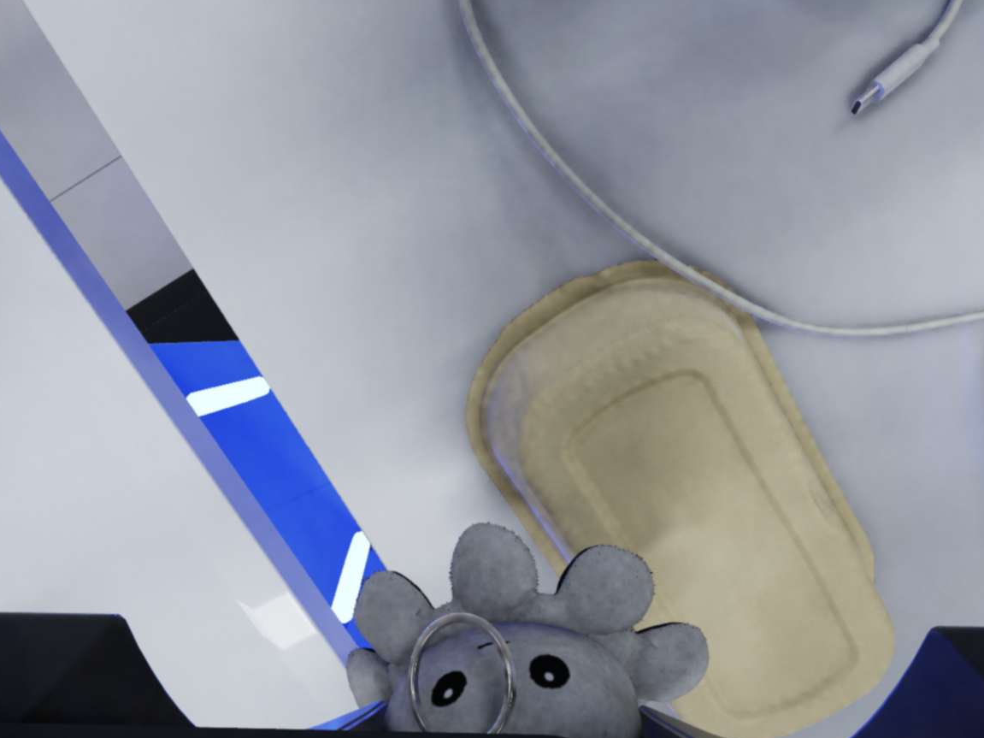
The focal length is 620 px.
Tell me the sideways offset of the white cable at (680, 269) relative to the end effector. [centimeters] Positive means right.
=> 5.5
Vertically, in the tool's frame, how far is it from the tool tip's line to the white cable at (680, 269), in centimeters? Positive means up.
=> 8.9
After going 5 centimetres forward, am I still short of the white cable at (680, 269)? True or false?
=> true
